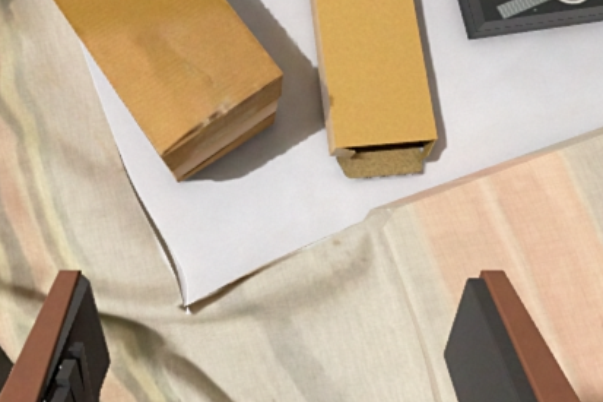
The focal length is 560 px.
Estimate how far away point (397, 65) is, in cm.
56.7
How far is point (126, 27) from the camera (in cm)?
45.4
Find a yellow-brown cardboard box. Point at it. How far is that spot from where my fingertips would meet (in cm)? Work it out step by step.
Where the fingertips would meet: at (279, 317), depth: about 11.7 cm
Yellow-brown cardboard box: at (389, 79), depth: about 56.3 cm
Ahead = object depth - fingertip depth = 56.3 - 11.7 = 44.6 cm
Right of the fingertips: about 13.2 cm
Down from the fingertips: about -9.0 cm
Distance = sqrt(ahead^2 + right^2 + down^2) = sqrt(44.6^2 + 13.2^2 + (-9.0)^2) = 47.4 cm
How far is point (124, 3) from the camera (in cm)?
45.9
